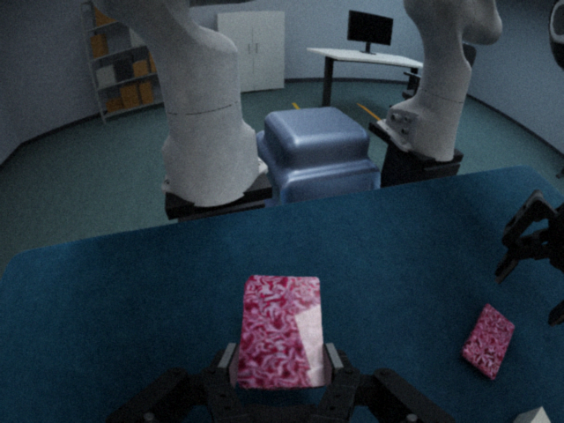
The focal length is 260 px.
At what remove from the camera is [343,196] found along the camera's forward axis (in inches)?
16.37

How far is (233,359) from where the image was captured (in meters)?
0.136

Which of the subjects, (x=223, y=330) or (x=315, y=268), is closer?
(x=223, y=330)

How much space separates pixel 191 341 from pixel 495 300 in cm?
39.1

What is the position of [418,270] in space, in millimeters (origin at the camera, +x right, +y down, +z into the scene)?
(181, 78, 303)

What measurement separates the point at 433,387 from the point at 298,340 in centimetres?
17.3

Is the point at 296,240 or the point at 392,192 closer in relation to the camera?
the point at 296,240

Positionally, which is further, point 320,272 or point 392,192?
point 392,192

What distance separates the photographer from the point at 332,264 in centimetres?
31.4

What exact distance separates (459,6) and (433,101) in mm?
214

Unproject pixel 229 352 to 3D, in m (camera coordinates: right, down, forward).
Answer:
(-0.033, 0.087, 0.141)

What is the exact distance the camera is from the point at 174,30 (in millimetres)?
214

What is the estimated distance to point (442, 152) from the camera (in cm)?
48.5

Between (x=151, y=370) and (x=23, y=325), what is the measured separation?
23.4 cm

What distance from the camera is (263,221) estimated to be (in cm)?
37.2

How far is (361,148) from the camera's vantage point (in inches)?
22.27

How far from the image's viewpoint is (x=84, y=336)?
0.717ft
